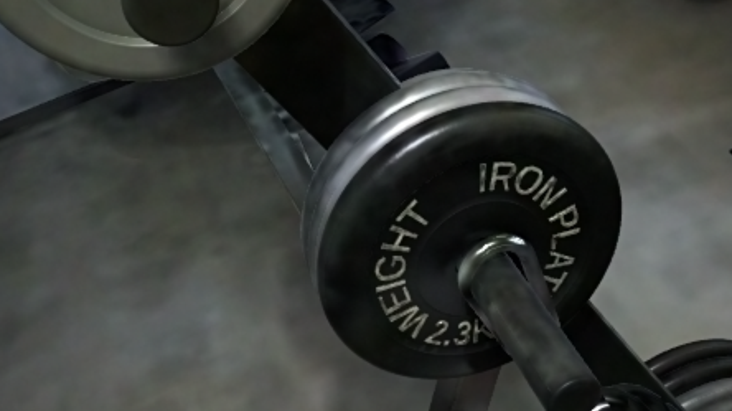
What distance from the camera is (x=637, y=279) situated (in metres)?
1.542

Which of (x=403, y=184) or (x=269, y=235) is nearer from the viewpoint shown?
(x=403, y=184)

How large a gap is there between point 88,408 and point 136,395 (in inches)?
3.48

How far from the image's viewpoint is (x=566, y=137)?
44.7cm

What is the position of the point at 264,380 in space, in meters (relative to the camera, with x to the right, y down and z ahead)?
(-0.172, 0.296, 1.597)

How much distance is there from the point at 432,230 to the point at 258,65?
0.373ft

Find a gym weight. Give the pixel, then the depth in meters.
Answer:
(558,172), 0.459 meters

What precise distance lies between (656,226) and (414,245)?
49.77 inches

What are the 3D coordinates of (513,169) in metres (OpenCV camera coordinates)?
(0.071, -0.017, 0.449)

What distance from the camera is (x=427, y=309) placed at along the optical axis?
0.482 meters

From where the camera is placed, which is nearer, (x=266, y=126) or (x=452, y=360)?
(x=452, y=360)

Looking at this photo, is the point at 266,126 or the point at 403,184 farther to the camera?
the point at 266,126

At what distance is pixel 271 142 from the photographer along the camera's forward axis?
74.25 inches

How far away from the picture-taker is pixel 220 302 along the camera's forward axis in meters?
1.787

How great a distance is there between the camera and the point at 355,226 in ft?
1.437

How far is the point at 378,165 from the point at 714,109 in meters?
1.570

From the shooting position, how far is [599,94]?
77.86 inches

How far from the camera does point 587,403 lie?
39.1 centimetres
